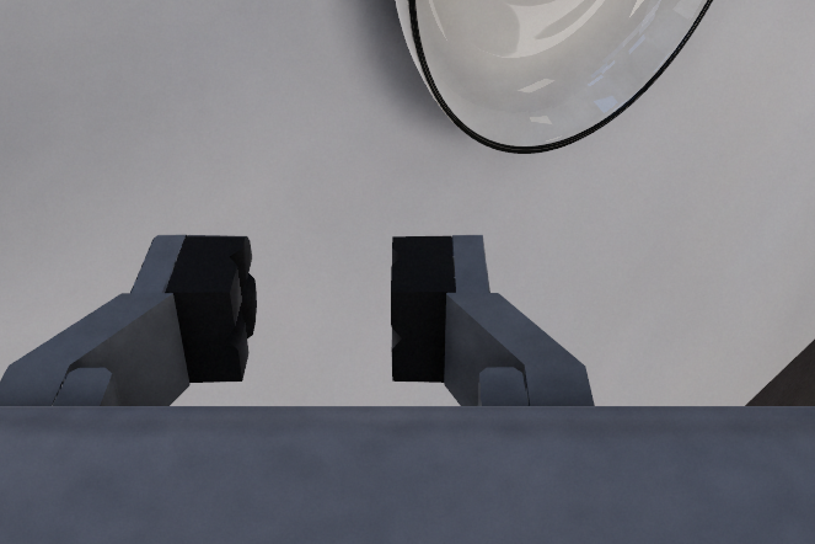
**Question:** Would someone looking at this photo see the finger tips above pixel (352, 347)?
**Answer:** yes

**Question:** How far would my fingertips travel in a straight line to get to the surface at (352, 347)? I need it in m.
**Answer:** 0.246 meters

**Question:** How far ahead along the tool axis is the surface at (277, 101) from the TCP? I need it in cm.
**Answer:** 14.9 centimeters

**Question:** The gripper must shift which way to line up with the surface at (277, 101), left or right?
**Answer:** left

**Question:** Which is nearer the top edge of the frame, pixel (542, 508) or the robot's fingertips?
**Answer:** the robot's fingertips

